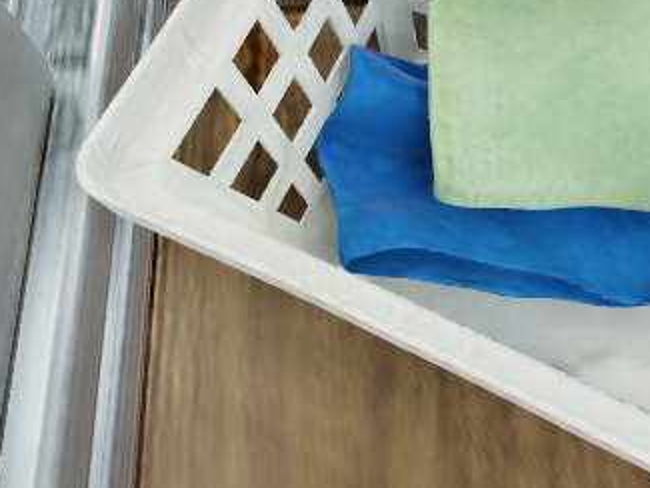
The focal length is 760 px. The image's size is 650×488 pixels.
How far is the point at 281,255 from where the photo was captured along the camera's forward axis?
12.0 cm

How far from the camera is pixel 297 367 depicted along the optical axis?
17.0 centimetres

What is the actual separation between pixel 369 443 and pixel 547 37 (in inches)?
3.50

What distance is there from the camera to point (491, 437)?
16.1 centimetres

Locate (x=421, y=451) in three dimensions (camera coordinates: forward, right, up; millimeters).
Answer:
(162, 19, -40)

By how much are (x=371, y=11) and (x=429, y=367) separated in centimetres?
8.2

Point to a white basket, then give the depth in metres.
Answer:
(647,379), 0.159 metres

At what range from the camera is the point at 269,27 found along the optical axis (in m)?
0.144

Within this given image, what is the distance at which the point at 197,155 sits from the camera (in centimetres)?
18.9

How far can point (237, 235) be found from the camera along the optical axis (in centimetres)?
12.3

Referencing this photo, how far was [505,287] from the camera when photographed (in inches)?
5.88

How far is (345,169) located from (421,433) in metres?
0.057

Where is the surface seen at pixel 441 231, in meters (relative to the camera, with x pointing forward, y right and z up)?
(0.153, 0.023, 0.003)

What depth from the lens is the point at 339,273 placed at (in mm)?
119

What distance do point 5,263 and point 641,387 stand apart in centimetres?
12.4
